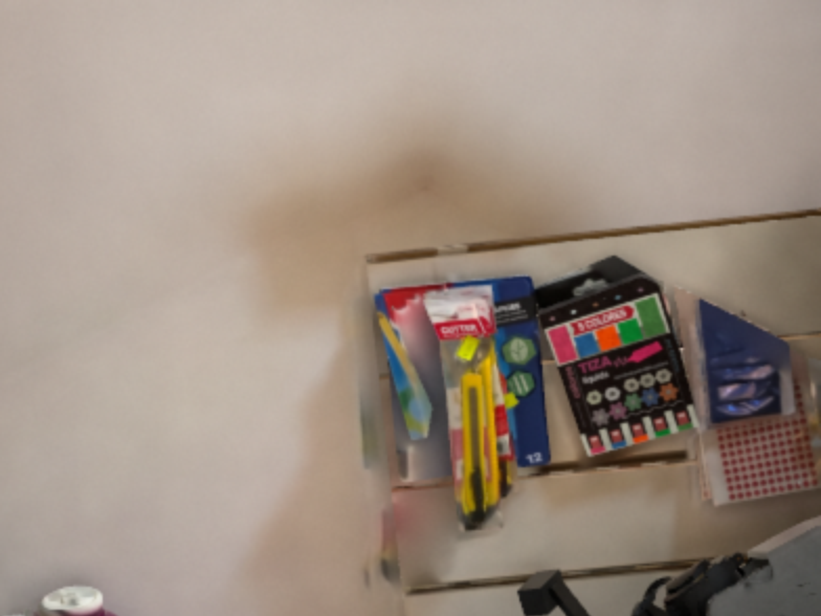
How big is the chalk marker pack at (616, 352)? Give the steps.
True size ~ 14.1 cm
Endpoints: (598, 289), (641, 441)
Apparent size = sqrt((641 - 598)**2 + (441 - 289)**2) = 158 px
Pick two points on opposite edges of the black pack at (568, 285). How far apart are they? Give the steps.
True size ~ 8.6 cm
Endpoints: (534, 297), (631, 264)
Apparent size = sqrt((631 - 534)**2 + (297 - 264)**2) = 102 px
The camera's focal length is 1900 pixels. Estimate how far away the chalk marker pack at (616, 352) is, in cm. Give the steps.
Depth = focal length * true size / apparent size = 1900 * 14.1 / 158 = 169.6 cm
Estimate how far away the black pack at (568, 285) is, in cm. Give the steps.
Depth = focal length * true size / apparent size = 1900 * 8.6 / 102 = 160.2 cm
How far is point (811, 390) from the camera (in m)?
1.61
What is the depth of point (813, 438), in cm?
162.8
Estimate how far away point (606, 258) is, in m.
1.61
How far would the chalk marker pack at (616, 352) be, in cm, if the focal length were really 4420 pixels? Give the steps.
Depth = focal length * true size / apparent size = 4420 * 14.1 / 158 = 394.4 cm
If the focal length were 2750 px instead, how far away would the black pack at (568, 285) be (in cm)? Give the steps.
Depth = focal length * true size / apparent size = 2750 * 8.6 / 102 = 231.9 cm
